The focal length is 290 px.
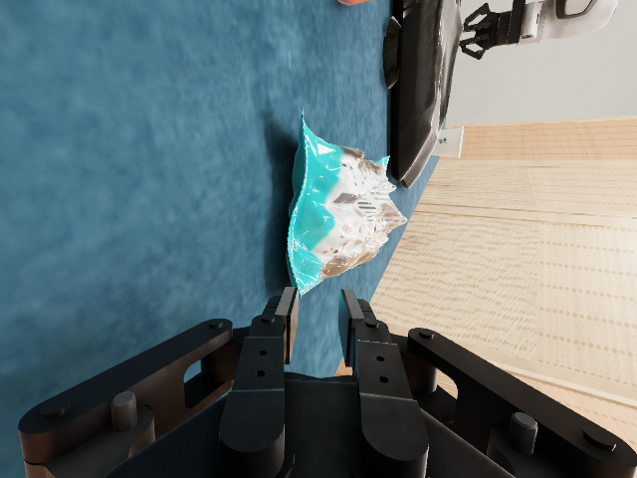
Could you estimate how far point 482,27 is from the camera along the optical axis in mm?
801

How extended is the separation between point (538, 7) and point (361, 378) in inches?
39.33

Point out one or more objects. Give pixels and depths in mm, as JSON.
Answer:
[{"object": "black backpack", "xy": [426, 36], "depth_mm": 409}]

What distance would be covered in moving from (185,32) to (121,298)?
0.13 meters

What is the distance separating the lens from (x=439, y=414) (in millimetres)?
96

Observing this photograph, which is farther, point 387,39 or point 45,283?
point 387,39

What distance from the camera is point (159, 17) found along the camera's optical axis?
0.13 m

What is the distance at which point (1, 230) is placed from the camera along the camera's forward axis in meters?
0.09

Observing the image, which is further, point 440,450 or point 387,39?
point 387,39

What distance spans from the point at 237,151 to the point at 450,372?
0.16 m

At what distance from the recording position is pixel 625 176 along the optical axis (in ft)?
3.27

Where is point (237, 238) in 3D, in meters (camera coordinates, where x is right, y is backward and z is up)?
(-0.054, -0.189, 0.000)

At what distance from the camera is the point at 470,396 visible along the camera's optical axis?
0.278 ft

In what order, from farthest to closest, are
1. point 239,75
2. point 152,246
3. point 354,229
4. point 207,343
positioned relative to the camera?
point 354,229 > point 239,75 > point 152,246 > point 207,343

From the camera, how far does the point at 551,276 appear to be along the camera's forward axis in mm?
759

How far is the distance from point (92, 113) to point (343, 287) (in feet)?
1.03

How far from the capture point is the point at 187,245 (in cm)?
15.5

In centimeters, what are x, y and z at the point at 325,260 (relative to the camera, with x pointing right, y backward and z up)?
(0.5, -24.8, -1.8)
